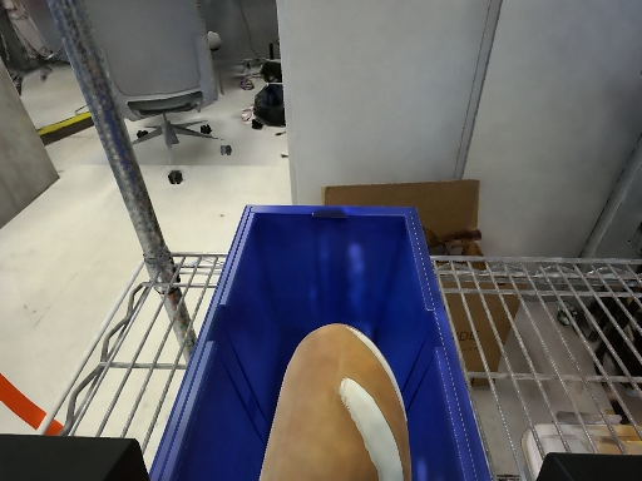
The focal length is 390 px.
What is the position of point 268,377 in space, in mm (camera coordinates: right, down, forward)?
(-43, 113, 324)

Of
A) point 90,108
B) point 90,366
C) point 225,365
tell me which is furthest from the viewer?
point 90,366

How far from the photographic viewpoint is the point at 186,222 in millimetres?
1794

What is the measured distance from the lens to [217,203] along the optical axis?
1916mm

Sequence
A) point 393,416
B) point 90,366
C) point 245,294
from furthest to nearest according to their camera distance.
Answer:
1. point 90,366
2. point 245,294
3. point 393,416

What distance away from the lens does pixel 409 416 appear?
0.25m

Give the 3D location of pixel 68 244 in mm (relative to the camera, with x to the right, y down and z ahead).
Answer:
(-1078, 19, 1676)

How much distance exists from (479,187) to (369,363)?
1.04m

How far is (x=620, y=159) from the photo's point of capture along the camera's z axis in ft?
3.39

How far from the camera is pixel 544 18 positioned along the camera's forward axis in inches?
33.28

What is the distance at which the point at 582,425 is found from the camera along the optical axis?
308 mm

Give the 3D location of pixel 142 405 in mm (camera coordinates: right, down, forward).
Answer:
(-497, 459, 1093)

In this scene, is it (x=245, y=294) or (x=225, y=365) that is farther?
(x=245, y=294)

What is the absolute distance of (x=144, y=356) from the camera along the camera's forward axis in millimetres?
1221

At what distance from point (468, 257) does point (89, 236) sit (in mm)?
1733

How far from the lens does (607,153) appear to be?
3.361 ft

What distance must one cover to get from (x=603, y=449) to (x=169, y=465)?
0.70 m

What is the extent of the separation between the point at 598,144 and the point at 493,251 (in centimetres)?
40.0

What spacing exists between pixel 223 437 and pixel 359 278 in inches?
6.50

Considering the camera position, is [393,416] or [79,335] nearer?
[393,416]

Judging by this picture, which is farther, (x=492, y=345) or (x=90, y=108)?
(x=492, y=345)

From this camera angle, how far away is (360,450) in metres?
0.14

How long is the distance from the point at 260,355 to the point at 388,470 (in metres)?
0.18
